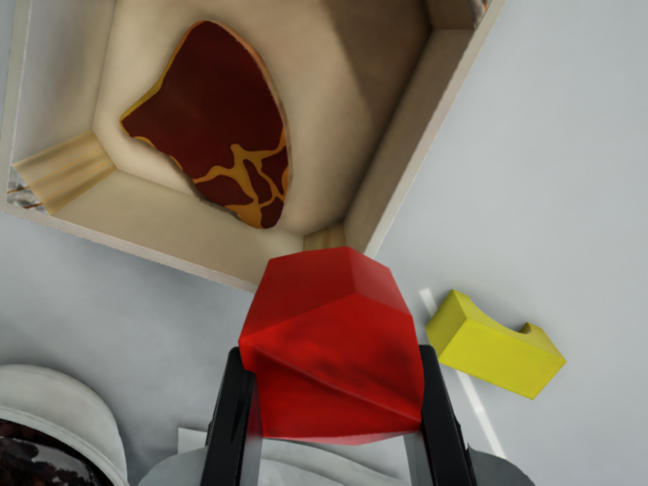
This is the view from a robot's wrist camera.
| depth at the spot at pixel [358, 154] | 8 in |
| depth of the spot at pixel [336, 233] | 9 in |
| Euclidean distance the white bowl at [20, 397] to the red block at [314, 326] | 8 in |
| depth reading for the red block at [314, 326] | 4 in |
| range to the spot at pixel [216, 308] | 10 in |
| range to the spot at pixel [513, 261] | 10 in |
